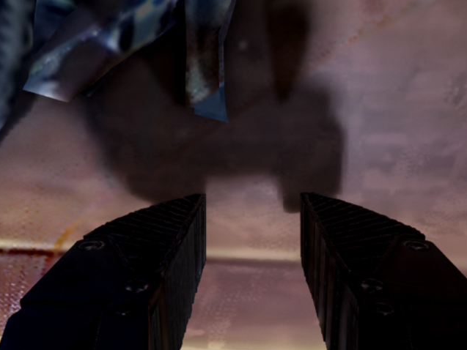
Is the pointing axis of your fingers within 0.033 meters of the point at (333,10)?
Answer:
no
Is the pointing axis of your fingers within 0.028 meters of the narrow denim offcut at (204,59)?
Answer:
no
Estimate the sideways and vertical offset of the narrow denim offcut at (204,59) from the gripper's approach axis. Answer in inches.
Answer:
left by 0.7 inches, up by 2.3 inches
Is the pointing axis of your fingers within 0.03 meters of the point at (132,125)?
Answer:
no
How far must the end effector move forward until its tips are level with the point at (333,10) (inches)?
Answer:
0.8 inches
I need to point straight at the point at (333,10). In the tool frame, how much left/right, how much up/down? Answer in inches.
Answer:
right by 1.2 inches, up by 3.0 inches
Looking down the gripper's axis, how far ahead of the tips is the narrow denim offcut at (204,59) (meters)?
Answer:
0.015 meters
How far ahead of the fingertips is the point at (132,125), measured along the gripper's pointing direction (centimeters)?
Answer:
2.4 centimeters
